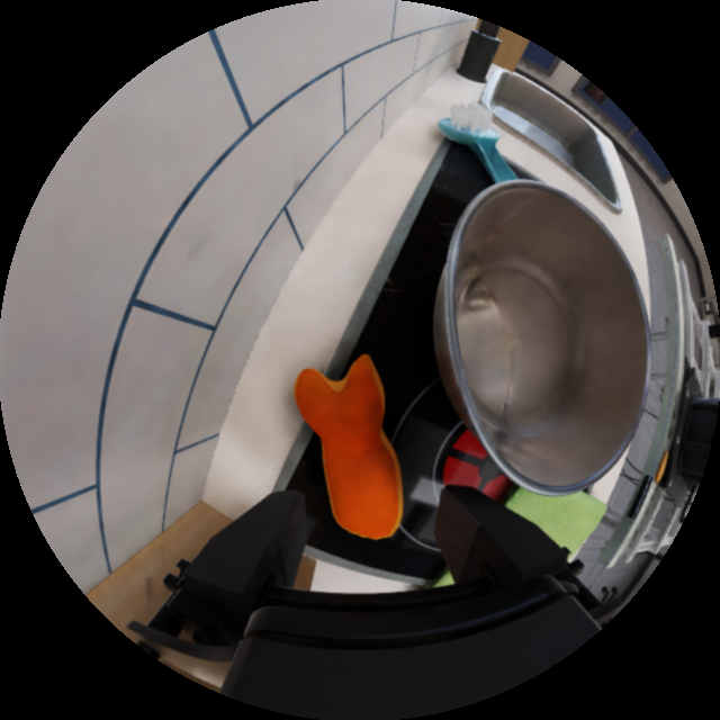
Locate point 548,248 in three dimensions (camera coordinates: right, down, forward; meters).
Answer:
(0.096, -0.057, 0.092)

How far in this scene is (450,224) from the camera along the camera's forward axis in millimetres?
109

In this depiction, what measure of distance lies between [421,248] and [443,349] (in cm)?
6.2

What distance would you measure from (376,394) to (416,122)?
0.190 metres

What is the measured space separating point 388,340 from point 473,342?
1.53 inches

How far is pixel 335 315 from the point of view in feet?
0.360

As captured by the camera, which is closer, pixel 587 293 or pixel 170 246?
pixel 170 246

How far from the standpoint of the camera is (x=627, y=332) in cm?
7.3

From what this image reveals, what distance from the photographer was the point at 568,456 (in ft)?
0.247

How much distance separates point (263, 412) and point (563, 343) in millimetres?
159

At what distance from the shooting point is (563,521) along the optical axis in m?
0.091

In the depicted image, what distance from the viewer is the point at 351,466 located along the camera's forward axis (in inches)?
3.25

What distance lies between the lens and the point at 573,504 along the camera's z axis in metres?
0.092

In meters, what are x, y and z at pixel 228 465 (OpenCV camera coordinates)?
(-0.065, 0.052, 0.105)

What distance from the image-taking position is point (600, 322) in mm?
89

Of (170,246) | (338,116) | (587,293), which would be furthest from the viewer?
(587,293)

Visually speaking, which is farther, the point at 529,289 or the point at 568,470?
the point at 529,289

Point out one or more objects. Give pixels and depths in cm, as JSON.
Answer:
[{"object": "metal container", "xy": [557, 422], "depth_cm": 9.6}, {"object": "orange toy", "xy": [367, 482], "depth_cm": 8.0}, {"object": "blue brush", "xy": [476, 119], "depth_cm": 8.6}]
